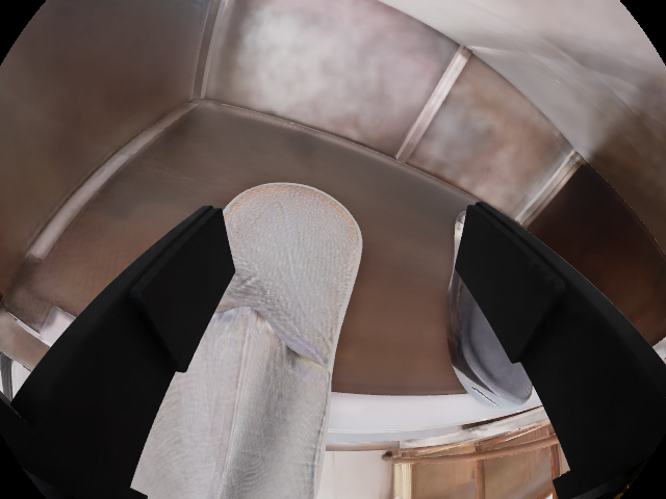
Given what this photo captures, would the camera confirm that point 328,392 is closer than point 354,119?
Yes

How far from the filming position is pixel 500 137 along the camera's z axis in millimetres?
386

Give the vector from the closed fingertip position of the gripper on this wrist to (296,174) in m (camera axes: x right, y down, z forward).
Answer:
(-0.046, -0.082, 0.210)

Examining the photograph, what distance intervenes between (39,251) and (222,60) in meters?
0.363

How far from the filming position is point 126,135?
211 mm

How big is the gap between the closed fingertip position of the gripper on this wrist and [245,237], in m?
0.127

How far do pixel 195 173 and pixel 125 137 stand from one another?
0.110 metres

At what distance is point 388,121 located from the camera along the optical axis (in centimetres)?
39.0

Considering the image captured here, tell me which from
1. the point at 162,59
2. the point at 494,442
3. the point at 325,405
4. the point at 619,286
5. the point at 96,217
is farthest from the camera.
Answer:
the point at 494,442

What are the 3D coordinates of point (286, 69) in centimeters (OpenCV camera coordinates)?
(-7.0, -27.5, 32.9)

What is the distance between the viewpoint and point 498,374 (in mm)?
160

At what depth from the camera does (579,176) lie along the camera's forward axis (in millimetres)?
376

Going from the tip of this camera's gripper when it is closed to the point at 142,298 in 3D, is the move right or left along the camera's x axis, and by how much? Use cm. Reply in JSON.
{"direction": "left", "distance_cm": 3.6}

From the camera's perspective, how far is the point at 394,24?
0.270m

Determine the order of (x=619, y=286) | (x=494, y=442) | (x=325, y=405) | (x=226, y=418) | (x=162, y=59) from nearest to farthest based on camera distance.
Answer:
(x=226, y=418), (x=325, y=405), (x=162, y=59), (x=619, y=286), (x=494, y=442)

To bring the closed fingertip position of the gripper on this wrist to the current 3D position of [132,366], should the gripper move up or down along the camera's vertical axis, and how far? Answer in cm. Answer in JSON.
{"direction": "down", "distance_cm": 2.4}

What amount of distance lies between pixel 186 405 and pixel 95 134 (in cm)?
25.0

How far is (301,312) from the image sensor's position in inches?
6.28

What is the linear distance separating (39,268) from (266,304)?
0.186 meters

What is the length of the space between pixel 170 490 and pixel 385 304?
0.641 ft

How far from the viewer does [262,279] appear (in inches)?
6.49

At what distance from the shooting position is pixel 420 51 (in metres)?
0.297

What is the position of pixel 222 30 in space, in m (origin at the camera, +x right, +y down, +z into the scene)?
(-0.168, -0.331, 0.273)

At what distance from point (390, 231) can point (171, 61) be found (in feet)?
1.151

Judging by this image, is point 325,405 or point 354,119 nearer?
point 325,405

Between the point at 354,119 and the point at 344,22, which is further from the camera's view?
the point at 354,119

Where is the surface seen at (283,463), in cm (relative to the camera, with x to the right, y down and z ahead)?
(-2.2, 9.5, 8.7)
